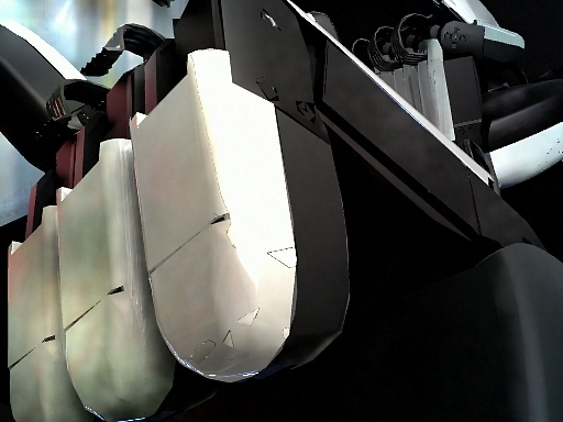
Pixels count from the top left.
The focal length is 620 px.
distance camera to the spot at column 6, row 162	0.233 meters
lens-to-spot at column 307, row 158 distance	0.066 meters
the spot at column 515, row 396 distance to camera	0.064 meters
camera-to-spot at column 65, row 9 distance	0.248 meters
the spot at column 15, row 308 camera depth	0.088 meters
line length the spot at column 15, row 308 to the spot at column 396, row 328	0.054 meters
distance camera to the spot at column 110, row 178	0.073 meters
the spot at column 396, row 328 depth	0.083 meters
